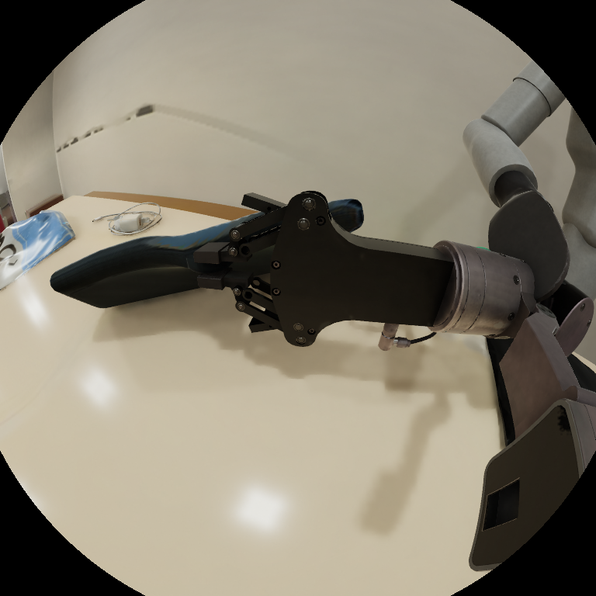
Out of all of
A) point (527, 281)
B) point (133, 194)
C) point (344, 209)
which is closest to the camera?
point (527, 281)

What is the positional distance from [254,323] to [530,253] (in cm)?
19.9

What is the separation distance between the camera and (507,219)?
125 millimetres

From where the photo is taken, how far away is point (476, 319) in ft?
0.327

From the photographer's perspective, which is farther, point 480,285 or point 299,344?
point 299,344

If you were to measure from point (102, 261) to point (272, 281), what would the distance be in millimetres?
124

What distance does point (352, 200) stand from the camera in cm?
20.9

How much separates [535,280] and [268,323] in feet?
0.584

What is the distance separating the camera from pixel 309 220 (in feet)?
0.340

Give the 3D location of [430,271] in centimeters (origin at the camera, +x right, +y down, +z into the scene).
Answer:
(6.9, -1.4, 10.7)

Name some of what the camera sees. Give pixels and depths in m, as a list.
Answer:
- coiled white charging cable (141, 230): 0.343 m

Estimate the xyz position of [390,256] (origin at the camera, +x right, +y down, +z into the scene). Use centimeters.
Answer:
(4.6, -2.1, 10.7)

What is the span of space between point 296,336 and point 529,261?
169mm

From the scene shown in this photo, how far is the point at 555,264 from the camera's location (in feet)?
0.249

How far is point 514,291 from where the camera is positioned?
0.299ft

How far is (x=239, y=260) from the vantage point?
0.126m

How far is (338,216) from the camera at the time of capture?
0.667 feet

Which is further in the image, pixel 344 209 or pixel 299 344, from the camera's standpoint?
pixel 344 209
